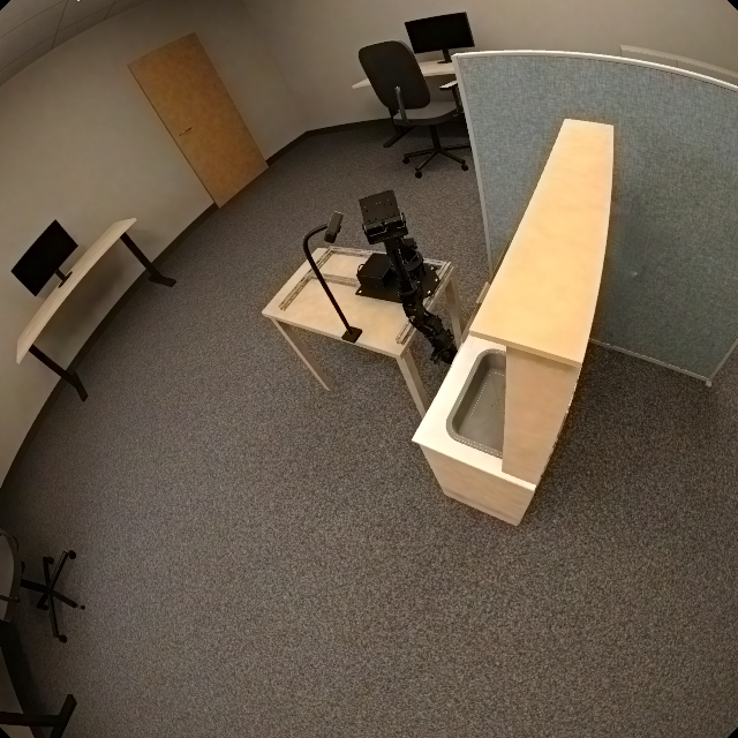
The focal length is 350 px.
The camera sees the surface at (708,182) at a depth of 51.7 cm.
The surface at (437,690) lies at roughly 77.4 cm from the camera.
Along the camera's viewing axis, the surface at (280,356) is 179.9 cm out.
